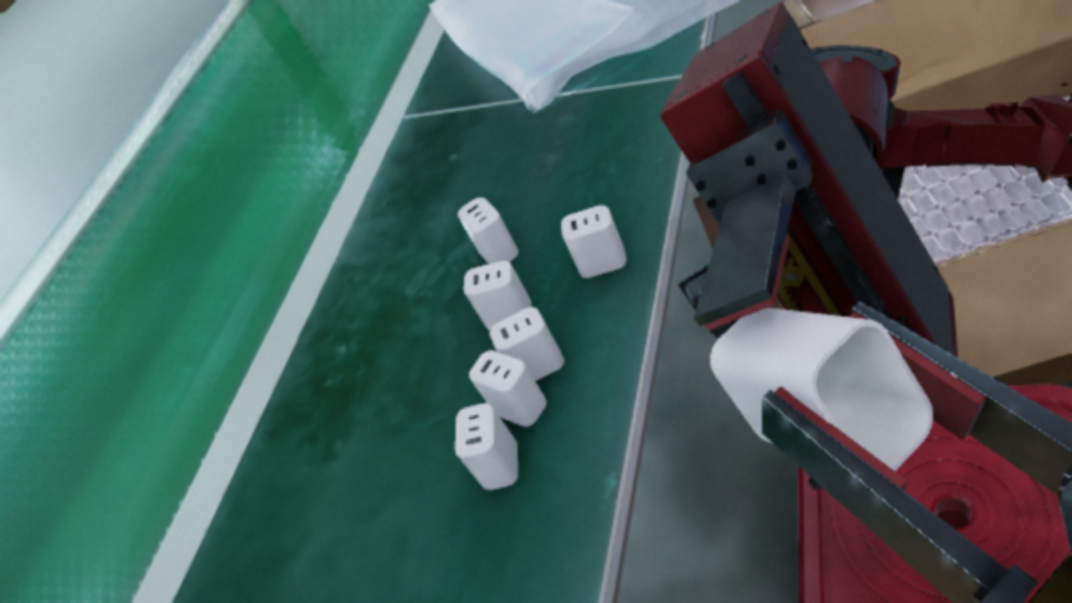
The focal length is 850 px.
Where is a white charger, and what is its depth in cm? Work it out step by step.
Pixel: (498, 384)
Edges: (481, 355), (537, 418)
Span in the image = sqrt((537 - 481)**2 + (418 - 355)**2) = 84 px
Physical span ~ 6.6 cm
Distance from the camera = focal length * physical span / span in the image = 850 * 6.6 / 84 = 66.8 cm
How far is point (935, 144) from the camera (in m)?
0.495
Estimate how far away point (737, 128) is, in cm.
31.2
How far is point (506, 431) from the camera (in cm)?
64.0
